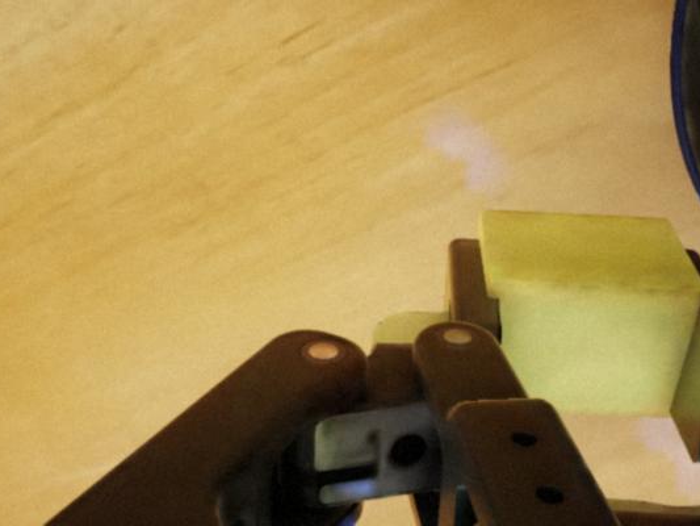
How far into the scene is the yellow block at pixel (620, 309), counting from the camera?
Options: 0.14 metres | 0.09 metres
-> 0.14 metres
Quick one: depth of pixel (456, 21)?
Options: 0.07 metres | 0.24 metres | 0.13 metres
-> 0.24 metres
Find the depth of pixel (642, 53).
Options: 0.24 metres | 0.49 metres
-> 0.24 metres
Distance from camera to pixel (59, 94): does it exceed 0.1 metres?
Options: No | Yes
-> Yes
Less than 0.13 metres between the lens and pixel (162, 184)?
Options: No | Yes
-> No
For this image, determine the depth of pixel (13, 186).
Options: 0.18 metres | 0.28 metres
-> 0.28 metres
